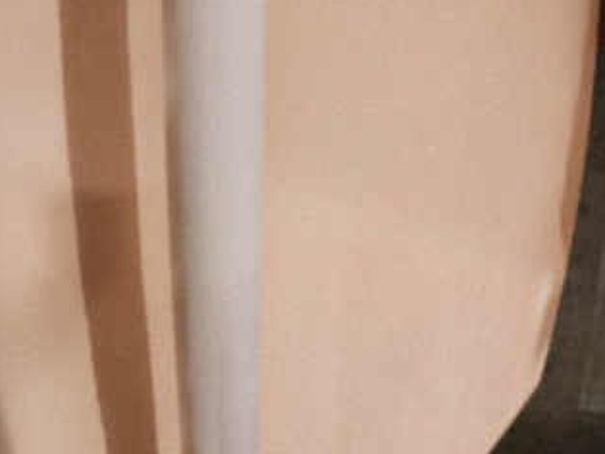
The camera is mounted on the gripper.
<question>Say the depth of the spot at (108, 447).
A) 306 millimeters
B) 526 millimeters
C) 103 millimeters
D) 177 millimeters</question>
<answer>C) 103 millimeters</answer>
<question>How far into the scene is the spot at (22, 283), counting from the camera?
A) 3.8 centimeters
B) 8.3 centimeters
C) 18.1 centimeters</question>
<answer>B) 8.3 centimeters</answer>
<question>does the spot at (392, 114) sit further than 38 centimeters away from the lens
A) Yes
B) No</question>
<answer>B) No</answer>
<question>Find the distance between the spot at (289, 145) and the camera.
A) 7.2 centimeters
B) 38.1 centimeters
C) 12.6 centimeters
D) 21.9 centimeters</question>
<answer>C) 12.6 centimeters</answer>
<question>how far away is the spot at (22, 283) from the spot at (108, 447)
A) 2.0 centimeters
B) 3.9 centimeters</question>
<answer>B) 3.9 centimeters</answer>
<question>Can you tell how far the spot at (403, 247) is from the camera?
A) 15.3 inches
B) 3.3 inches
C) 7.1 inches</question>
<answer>C) 7.1 inches</answer>
